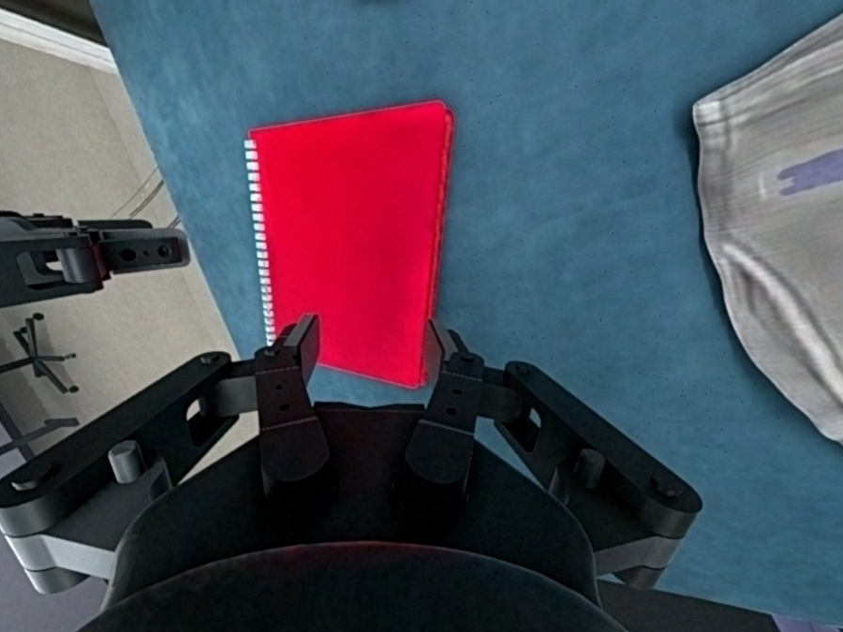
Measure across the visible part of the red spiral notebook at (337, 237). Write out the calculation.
Physical size ≈ 21.3 cm
Edge pixels: (324, 365), (351, 114)
Size in pixels = √((351 − 324)² + (365 − 114)²) = 252 px
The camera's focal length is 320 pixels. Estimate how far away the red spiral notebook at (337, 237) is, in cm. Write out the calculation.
Distance from the camera = focal length × physical size / size in pixels = 320 × 21.3 / 252 = 27.0 cm
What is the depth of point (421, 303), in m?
0.25
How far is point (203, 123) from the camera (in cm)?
29.2
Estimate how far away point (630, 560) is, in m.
0.07
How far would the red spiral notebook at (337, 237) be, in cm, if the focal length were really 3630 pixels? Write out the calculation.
Distance from the camera = focal length × physical size / size in pixels = 3630 × 21.3 / 252 = 306.8 cm
